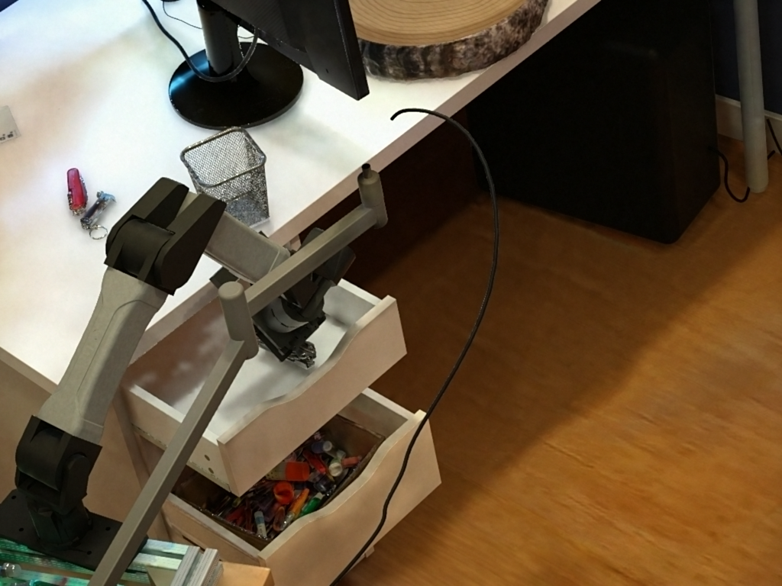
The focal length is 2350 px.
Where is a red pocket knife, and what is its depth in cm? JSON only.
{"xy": [77, 193], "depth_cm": 328.8}
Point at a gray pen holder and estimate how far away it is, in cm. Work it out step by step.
Location: (240, 204)
Opposite edges: (214, 135), (255, 225)
Apparent span = √((255 − 214)² + (225 − 135)²) = 99 px
True span ≈ 13.5 cm
Depth = focal length × true span / apparent span = 2350 × 13.5 / 99 = 320.5 cm
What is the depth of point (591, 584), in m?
3.605
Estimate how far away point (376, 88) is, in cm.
339.2
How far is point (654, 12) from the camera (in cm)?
393.8
